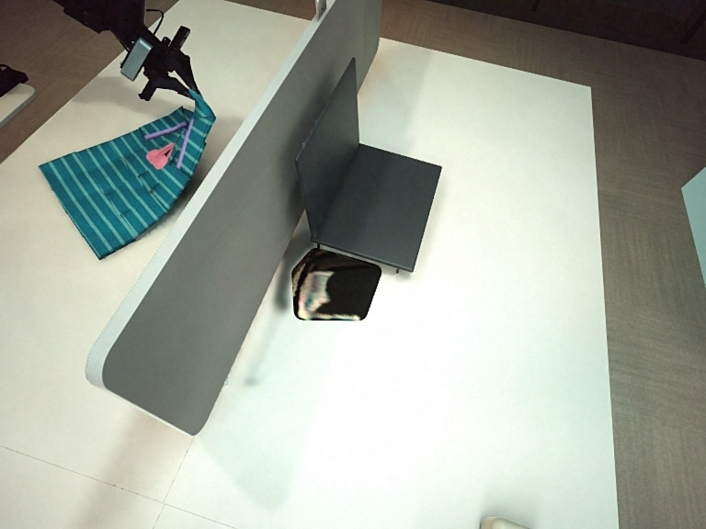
Prompt: Please report the distance between the lens and the dark grey l-shaped panels seen at <345, 186>. Measure in centimetres. Leave out the unit.
Response: 91.5

Prompt: Estimate the depth separation of point <427, 264> relative to point <334, 471>. Measure in centimetres. Leave out the unit.
Response: 22.6

Prompt: camera distance: point <69, 169> less than point <268, 240>?
Response: no

Prompt: Distance of point <369, 267> from the lens? Measure in centimetres. Leave out the unit.
Response: 85.9

Prompt: How far is point <80, 269> away from the dark grey l-shaped panels seen at <345, 186>? Measure in centimetres. Leave out the unit.
Response: 57.4

